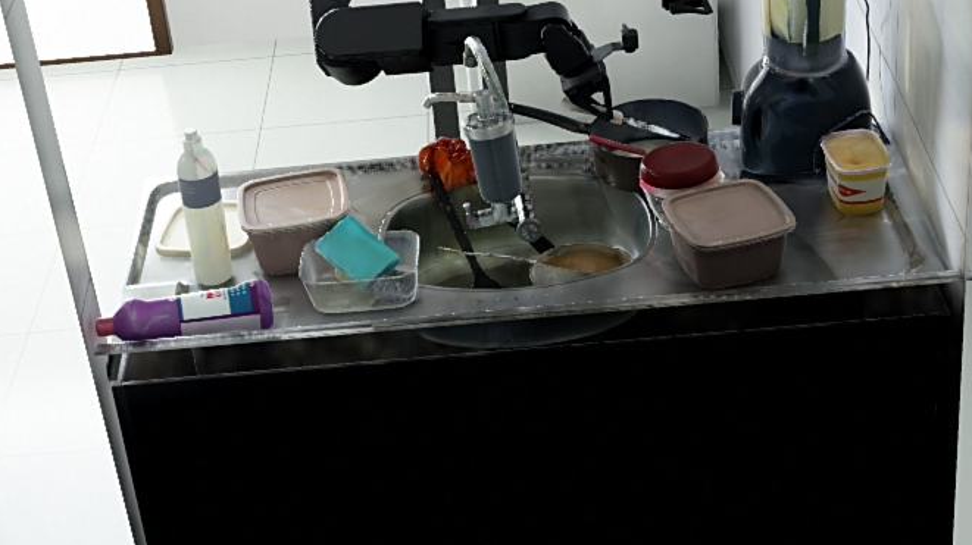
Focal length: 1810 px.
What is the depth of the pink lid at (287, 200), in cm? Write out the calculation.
Physical size ≈ 16.6 cm
Edge pixels: (238, 209), (348, 191)
Size in the image = √((348 - 238)² + (209 - 191)²) = 111 px
Distance = focal length · physical size / size in the image = 1810 · 16.6 / 111 = 270.7 cm
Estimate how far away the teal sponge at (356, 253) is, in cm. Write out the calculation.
Physical size ≈ 7.2 cm
Edge pixels: (342, 271), (373, 234)
Size in the image = √((373 - 342)² + (271 - 234)²) = 48 px
Distance = focal length · physical size / size in the image = 1810 · 7.2 / 48 = 271.5 cm
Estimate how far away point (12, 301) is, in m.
4.26
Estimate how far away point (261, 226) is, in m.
2.65
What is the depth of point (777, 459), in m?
2.64
